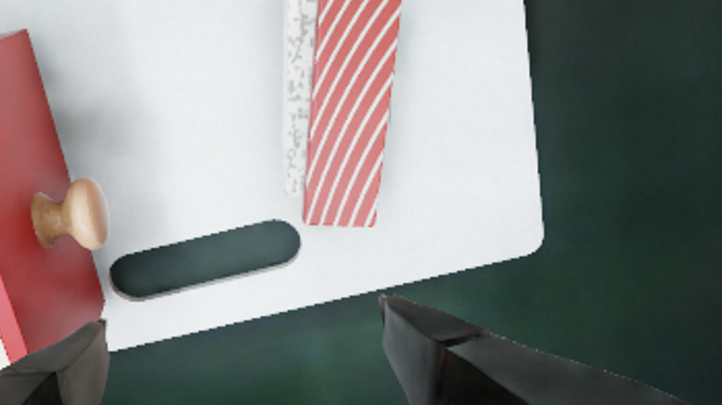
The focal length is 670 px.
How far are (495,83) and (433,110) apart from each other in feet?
0.080

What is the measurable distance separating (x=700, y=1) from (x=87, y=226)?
233 millimetres

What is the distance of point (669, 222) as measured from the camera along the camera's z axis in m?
0.304

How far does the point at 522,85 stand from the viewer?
10.43 inches

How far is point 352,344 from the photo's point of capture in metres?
0.301

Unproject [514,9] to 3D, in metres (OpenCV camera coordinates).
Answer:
(0.053, -0.069, 0.254)

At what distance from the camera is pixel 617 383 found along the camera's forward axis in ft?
0.333

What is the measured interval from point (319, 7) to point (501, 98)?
0.087 metres

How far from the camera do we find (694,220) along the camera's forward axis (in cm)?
30.6

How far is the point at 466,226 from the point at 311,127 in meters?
0.090

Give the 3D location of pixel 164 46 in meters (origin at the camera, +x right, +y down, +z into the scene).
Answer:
(-0.071, -0.056, 0.235)

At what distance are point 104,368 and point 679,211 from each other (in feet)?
0.824

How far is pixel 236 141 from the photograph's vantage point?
253 mm

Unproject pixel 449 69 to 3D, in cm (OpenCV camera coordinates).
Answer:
(3.1, -4.9, 25.7)

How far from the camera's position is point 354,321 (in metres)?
0.297

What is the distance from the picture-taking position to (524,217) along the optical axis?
11.24 inches

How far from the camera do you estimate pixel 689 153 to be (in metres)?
0.294
